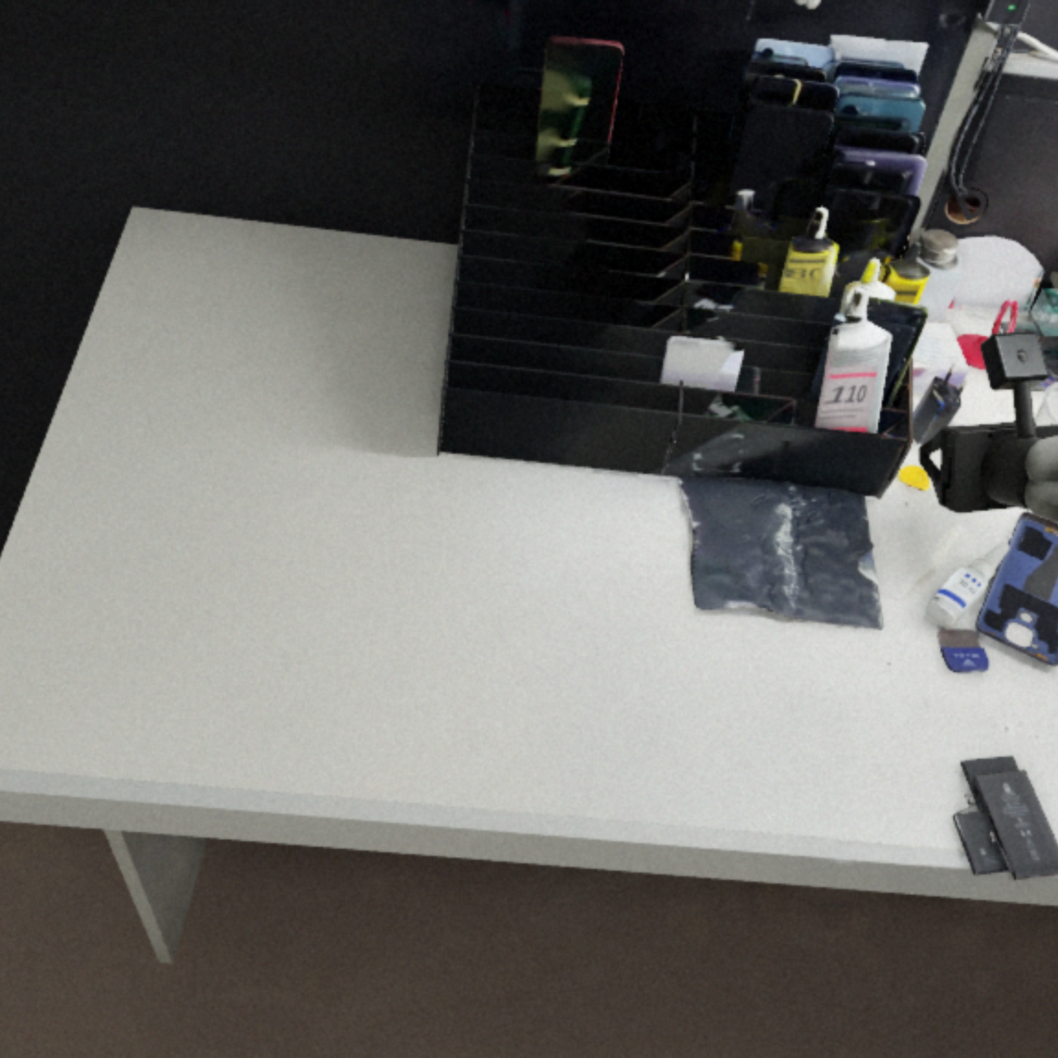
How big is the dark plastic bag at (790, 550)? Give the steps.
Physical size: about 16.1 cm
Edges: (692, 539), (874, 560)
Size in pixels = sqrt((874 - 692)^2 + (560 - 539)^2) = 183 px
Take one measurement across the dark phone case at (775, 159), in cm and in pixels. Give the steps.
Physical size: about 7.5 cm
Edges: (736, 150), (818, 169)
Size in pixels = sqrt((818 - 736)^2 + (169 - 150)^2) = 84 px
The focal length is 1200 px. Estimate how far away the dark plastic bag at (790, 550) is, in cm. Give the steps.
Depth = focal length * physical size / size in pixels = 1200 * 16.1 / 183 = 105.6 cm
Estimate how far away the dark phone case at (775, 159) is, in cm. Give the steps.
Depth = focal length * physical size / size in pixels = 1200 * 7.5 / 84 = 107.1 cm
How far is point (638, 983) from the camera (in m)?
1.56
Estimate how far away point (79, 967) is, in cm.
149.9
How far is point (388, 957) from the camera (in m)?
1.54
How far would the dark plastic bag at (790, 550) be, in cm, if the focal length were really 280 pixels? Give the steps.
Depth = focal length * physical size / size in pixels = 280 * 16.1 / 183 = 24.6 cm
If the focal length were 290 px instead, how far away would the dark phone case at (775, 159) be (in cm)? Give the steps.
Depth = focal length * physical size / size in pixels = 290 * 7.5 / 84 = 25.9 cm
